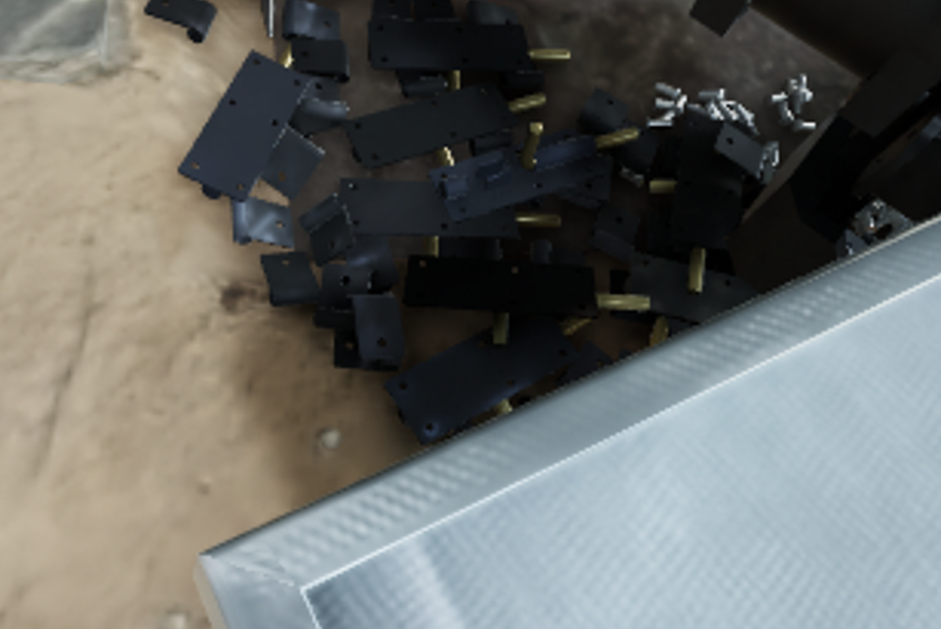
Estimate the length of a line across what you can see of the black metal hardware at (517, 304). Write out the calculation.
True size ≈ 7.5 cm
Endpoints: (401, 297), (597, 310)
Apparent size = √((597 - 401)² + (310 - 297)²) = 196 px
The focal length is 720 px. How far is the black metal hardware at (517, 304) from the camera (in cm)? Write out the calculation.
Depth = focal length · true size / apparent size = 720 · 7.5 / 196 = 27.6 cm
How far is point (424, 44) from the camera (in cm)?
32.7
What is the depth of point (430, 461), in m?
0.075
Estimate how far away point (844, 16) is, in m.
0.148
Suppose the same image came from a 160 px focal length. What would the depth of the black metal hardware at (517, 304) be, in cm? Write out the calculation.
Depth = focal length · true size / apparent size = 160 · 7.5 / 196 = 6.1 cm
